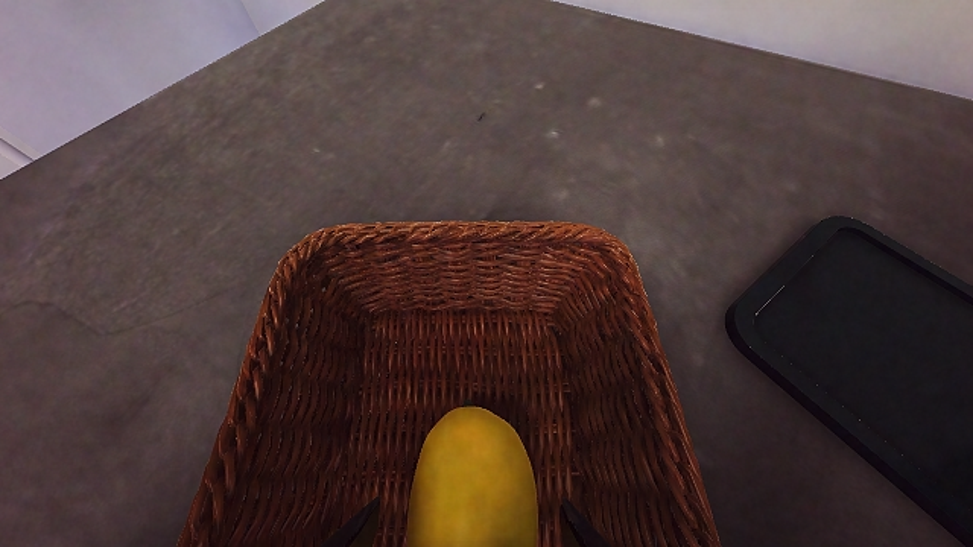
Tell the distance of the fingers tips to point (260,228). (Unit: meters) Return JSON. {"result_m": 0.264}
If I wanted my jaws lined up with point (163,295), how far would I slide sideways (meters)? Return JSON. Use signs: + is right. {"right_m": -0.234}
Should the TCP slide left or right to align with point (383,418)? Return JSON. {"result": "left"}
What's the along-axis gap between the gripper tips and point (163,295) (meters)? Return JSON. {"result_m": 0.113}
vertical gripper-frame offset to point (383,418) (meters)? Return JSON. Positive means up. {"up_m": 0.012}
